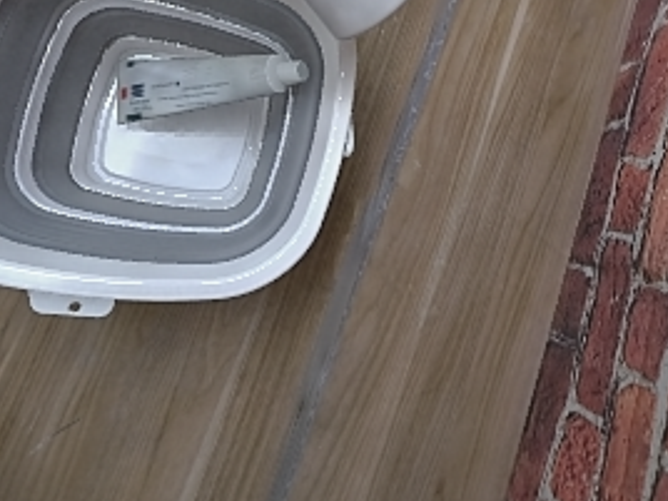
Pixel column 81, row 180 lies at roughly 0.522 metres from the camera.
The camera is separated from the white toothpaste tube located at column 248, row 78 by 0.431 metres.
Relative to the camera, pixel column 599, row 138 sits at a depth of 0.626 metres.
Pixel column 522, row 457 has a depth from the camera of 0.661 metres.
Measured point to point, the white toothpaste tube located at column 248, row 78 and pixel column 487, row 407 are 0.465 metres apart.
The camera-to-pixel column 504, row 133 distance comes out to 0.604 metres.
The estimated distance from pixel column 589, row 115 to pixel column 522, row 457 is 0.433 metres.
